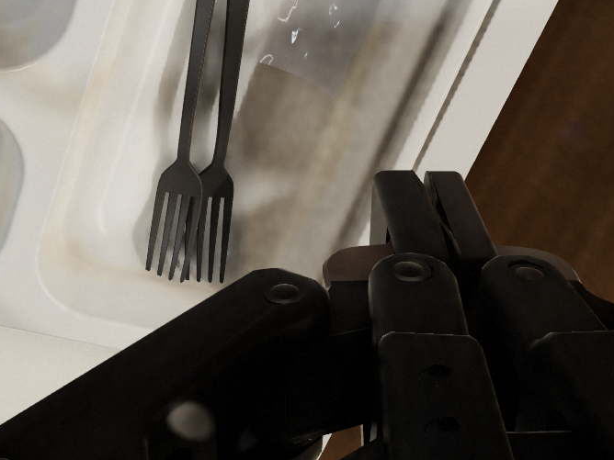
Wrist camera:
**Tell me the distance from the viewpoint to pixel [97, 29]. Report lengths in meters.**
0.227m

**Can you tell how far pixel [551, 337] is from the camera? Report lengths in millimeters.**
105mm

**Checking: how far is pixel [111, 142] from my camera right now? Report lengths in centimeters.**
27.8cm

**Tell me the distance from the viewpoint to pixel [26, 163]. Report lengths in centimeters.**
23.9cm

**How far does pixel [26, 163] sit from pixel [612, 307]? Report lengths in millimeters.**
166mm

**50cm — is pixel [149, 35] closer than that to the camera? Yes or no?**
yes

